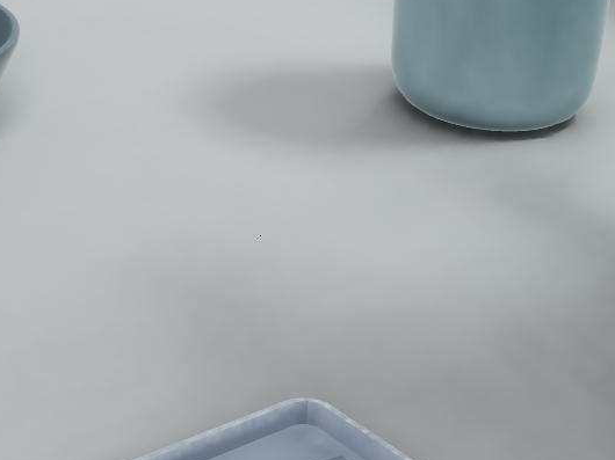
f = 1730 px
is pixel 233,337 closer than 180 millimeters to the camera
Answer yes or no.

no

Work out how far pixel 158,422 is from the camera's viewpoint.

Somewhere near 368 millimeters.

What's the camera depth reading for pixel 441,345?

Close to 405 millimeters.

What is the depth value of pixel 74,90?

536 millimeters, roughly.

Pixel 503,148 nearer to the lens than pixel 33,306? Answer yes or no.

no

